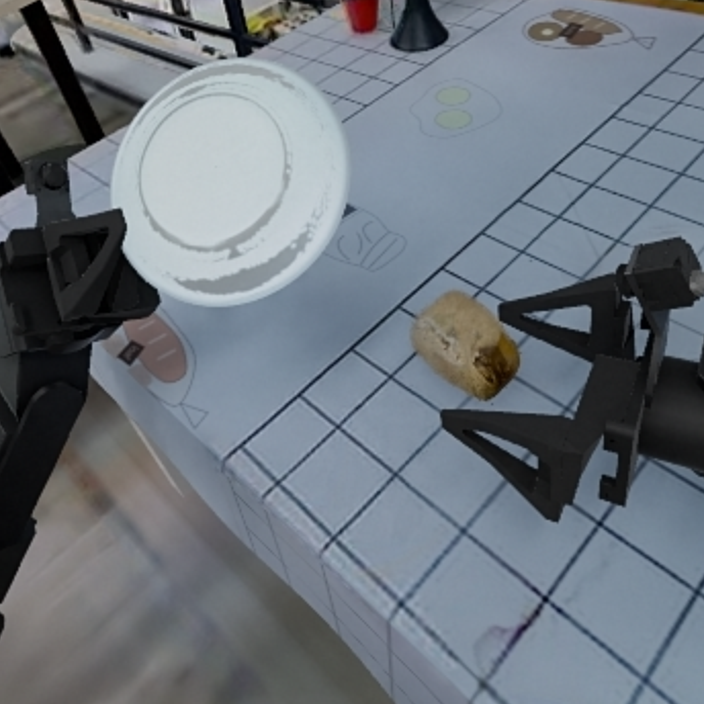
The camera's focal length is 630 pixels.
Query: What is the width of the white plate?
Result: 15.4 centimetres
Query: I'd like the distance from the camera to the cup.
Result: 107.9 centimetres
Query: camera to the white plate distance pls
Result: 36.9 centimetres
